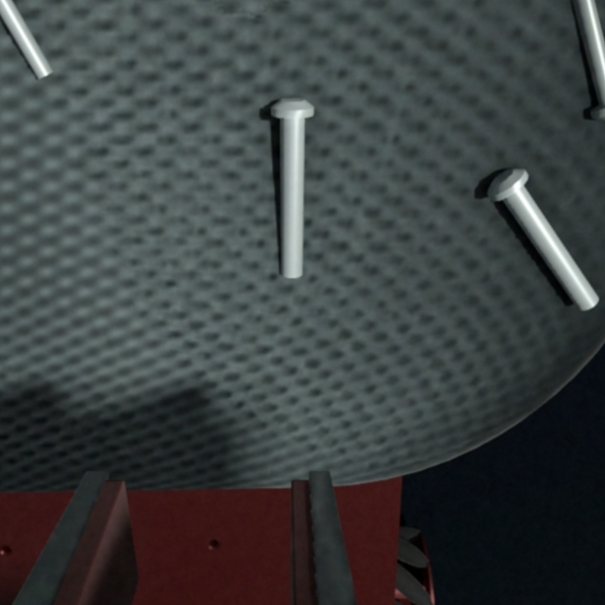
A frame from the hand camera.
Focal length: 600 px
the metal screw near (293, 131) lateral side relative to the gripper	right
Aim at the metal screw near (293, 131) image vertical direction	up
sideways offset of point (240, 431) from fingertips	right: 0.2 cm
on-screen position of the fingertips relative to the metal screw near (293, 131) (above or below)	below
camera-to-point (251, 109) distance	11.7 cm
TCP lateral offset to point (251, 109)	right: 0.6 cm
